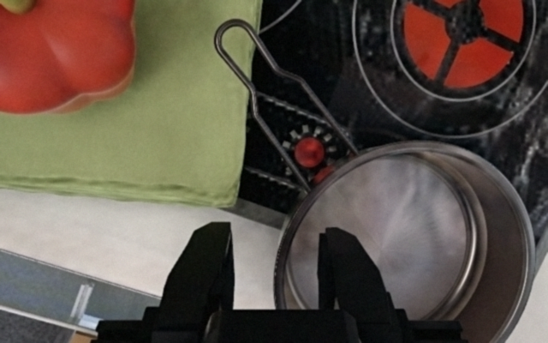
Operator: Which is closer: the spot at pixel (x=235, y=3), the silver pot at (x=469, y=235)?
Robot: The spot at pixel (x=235, y=3) sits closer.
Operator: Tell me the distance between the spot at pixel (x=201, y=139) and the silver pot at (x=469, y=235). In cm, please.
Robot: Best guess: 12 cm.
Operator: Where along the depth axis is the spot at pixel (x=201, y=139), counting from the camera? In cm, please.
Robot: Maybe 16 cm.
Operator: Find the distance between the spot at pixel (x=249, y=311) and the spot at pixel (x=431, y=282). In cm, please.
Robot: They're about 13 cm apart.
